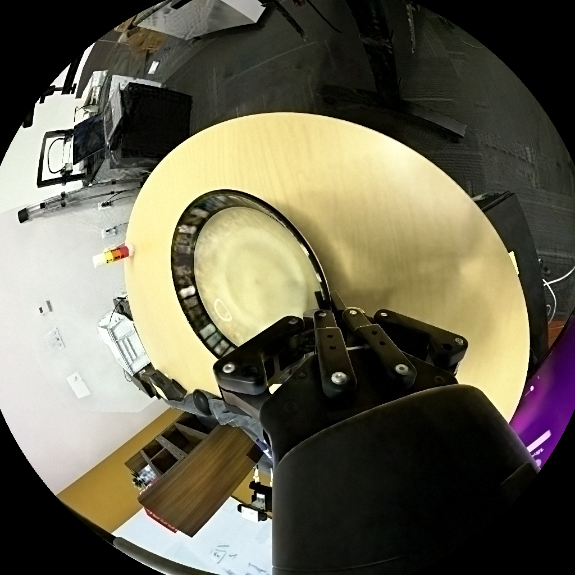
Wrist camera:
<question>Report the point-to-point distance between the surface at (x=333, y=381) and the laptop @ (x=93, y=139).</question>
<answer>1569 mm</answer>
<question>Out of the glue stick @ (x=117, y=256) and the surface at (x=332, y=60), which is closer in?</question>
<answer>the glue stick @ (x=117, y=256)</answer>
<question>Kindly provide the distance between the glue stick @ (x=117, y=256) and the surface at (x=406, y=161).</question>
<answer>580 mm</answer>
<question>What's the depth of the surface at (x=333, y=381) in this frame?</question>
<answer>68 mm</answer>
<question>The laptop @ (x=93, y=139) closer than the surface at (x=112, y=304)? True or false?</question>
<answer>true</answer>
<question>quick check: the surface at (x=228, y=255) or the surface at (x=441, y=210) closer to cam?</question>
<answer>the surface at (x=441, y=210)</answer>
<question>Out of the surface at (x=406, y=161) and the surface at (x=396, y=70), which is closer in?</question>
<answer>the surface at (x=406, y=161)</answer>
